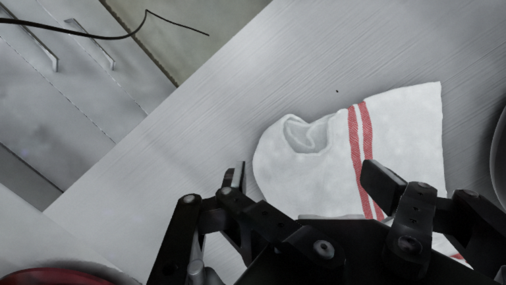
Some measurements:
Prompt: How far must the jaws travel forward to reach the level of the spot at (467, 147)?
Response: about 2.6 inches

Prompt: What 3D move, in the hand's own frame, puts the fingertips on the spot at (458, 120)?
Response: right: 7.1 inches, then up: 0.8 inches, then forward: 2.6 inches

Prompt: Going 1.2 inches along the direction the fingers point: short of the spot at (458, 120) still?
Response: yep

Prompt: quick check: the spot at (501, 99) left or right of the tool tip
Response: right

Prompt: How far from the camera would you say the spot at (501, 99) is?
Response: about 8.3 inches

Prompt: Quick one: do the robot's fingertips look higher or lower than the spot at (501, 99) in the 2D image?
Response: lower

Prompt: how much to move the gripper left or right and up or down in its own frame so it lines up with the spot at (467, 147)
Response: right: 7.9 inches, then down: 0.4 inches

